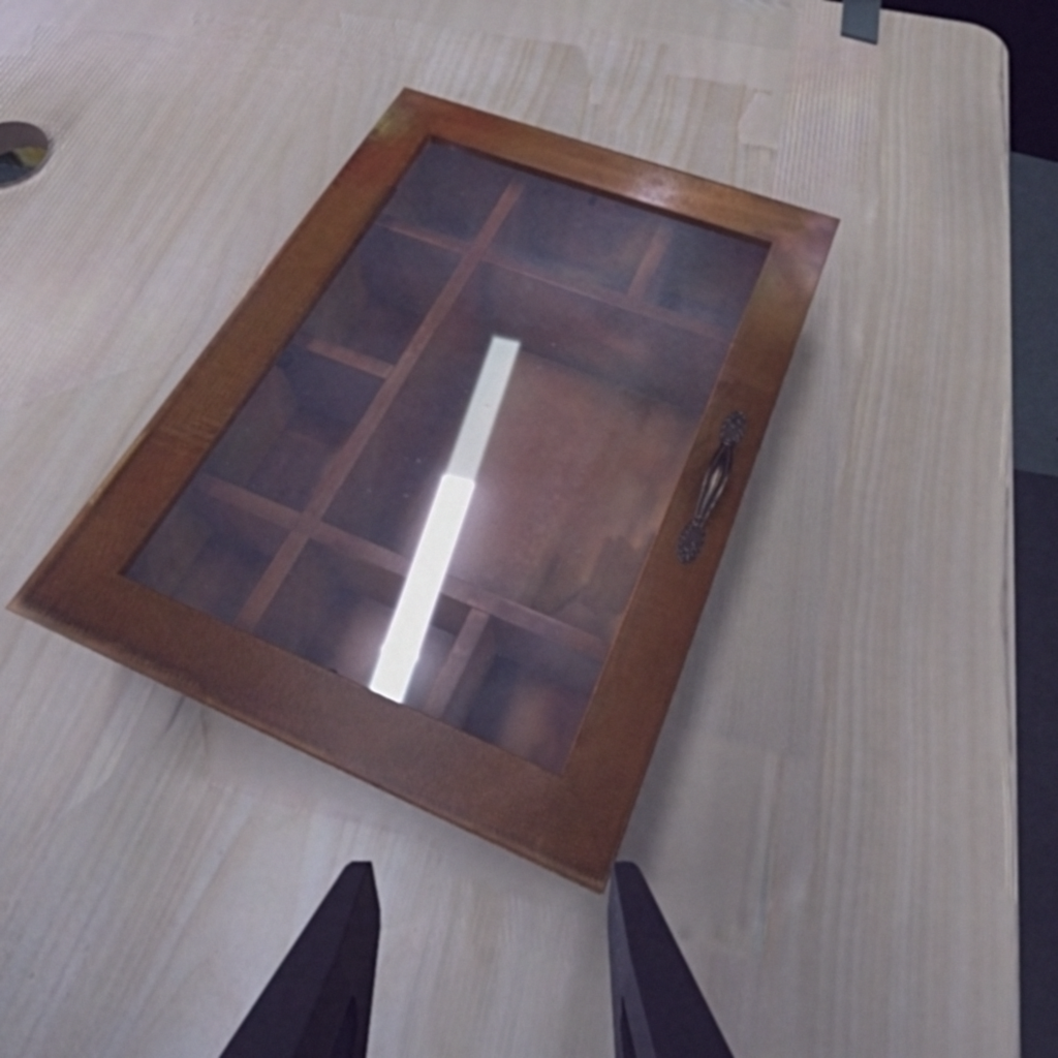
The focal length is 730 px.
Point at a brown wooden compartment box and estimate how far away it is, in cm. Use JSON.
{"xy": [494, 633], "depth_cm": 22.0}
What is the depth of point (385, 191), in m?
0.29
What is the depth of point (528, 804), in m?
0.20
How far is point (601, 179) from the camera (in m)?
0.29
